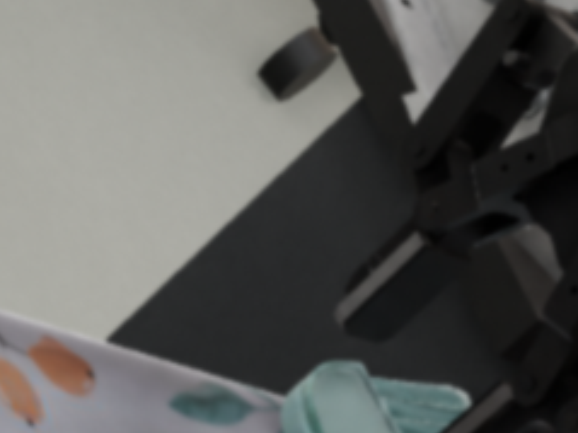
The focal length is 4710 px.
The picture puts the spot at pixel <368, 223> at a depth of 1.62m.
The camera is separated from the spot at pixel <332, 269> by 1.63m.
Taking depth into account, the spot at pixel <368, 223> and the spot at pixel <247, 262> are 0.06m apart.
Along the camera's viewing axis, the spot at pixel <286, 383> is 1.63m out.
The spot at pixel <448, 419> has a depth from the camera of 1.46m.
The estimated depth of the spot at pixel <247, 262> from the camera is 1.66m.
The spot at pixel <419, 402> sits 1.46m from the camera.
